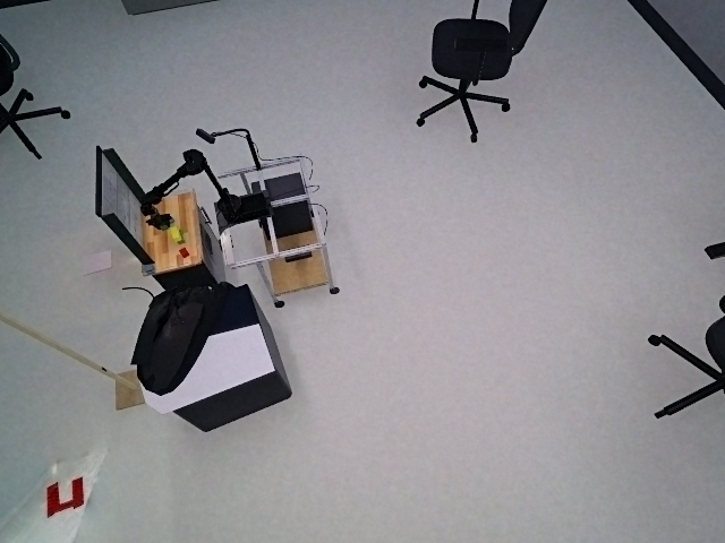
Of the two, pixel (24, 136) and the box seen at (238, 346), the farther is pixel (24, 136).
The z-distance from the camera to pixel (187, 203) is 2.12 m.
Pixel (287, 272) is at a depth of 2.36 m.
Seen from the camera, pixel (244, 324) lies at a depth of 1.89 m.
